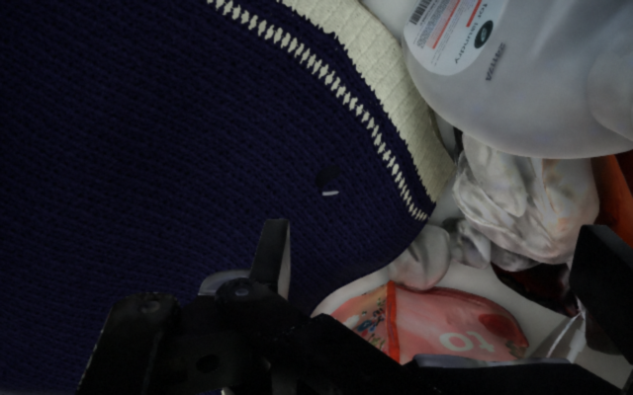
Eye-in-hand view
Between pixel (226, 48) and pixel (518, 146), the one that lies farther from the camera is pixel (226, 48).
Between pixel (270, 325) and pixel (572, 96), the one that lies farther from the camera is pixel (572, 96).
Between pixel (57, 363) and pixel (584, 277), the one that lies farther from the camera is pixel (57, 363).
From pixel (584, 277) to pixel (572, 96) it is 15.9 cm.
Pixel (107, 356) is at a depth of 9.5 cm.
Pixel (107, 356) lies at a distance from pixel (270, 325) of about 3.0 cm.
Pixel (226, 48) and pixel (57, 363) sit about 34.6 cm from each other.
